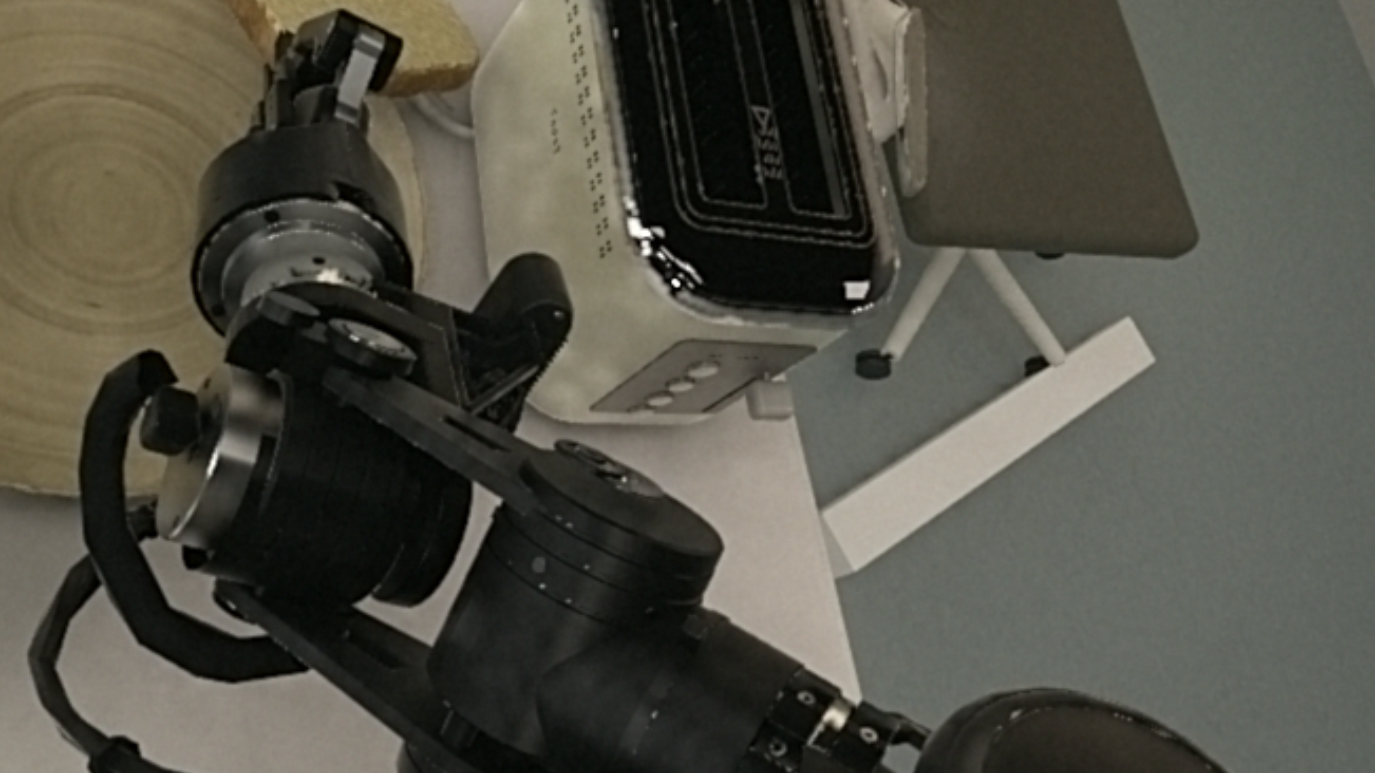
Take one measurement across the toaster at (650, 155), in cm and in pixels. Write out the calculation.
Physical size ≈ 21.6 cm
Edge pixels: (479, 173), (872, 132)
Size in pixels = √((872 - 479)² + (173 - 132)²) = 395 px
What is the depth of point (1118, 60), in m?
1.631
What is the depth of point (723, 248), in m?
0.559
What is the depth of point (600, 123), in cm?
57.9
